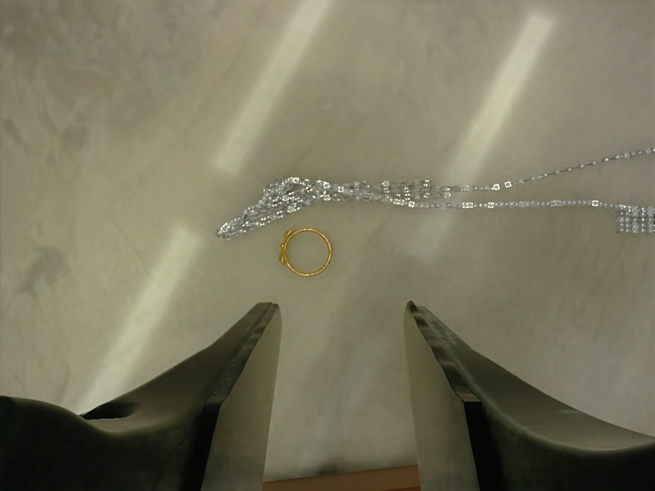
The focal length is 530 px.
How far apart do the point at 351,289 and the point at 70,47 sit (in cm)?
15.6

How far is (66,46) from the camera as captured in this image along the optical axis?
225mm

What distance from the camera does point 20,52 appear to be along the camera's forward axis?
22.5 centimetres

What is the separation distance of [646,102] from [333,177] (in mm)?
136

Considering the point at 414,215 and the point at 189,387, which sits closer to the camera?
the point at 189,387

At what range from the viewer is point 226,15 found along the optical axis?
227 millimetres

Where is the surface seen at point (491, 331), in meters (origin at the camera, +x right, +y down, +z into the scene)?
(0.067, 0.035, 0.217)

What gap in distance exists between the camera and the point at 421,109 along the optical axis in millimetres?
224

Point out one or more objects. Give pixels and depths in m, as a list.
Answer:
- silver chain necklace (622,213): 0.219 m
- gold ring (286,236): 0.214 m

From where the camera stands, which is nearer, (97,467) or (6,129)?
(97,467)

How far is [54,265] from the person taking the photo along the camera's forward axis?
218 mm

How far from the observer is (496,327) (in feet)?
0.71

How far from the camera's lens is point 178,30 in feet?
0.74

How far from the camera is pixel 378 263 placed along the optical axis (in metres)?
0.22

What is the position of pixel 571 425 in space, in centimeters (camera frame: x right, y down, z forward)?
(3.2, 2.4, 7.0)

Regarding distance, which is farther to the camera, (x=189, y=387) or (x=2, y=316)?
(x=2, y=316)

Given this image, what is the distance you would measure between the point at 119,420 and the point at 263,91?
180 mm

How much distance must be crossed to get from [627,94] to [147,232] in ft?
0.69
